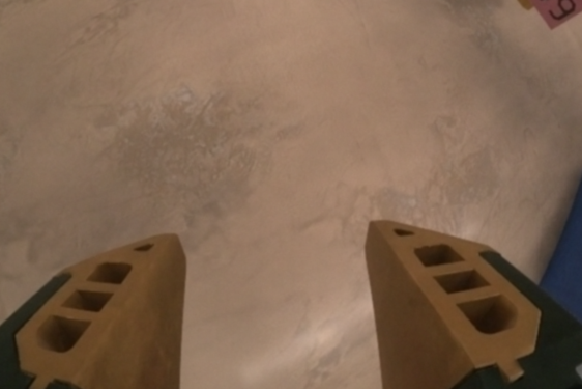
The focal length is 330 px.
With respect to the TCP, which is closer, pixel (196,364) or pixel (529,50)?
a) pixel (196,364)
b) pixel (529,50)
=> a
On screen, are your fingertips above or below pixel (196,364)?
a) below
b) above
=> b
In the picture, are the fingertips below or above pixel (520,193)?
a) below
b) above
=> a
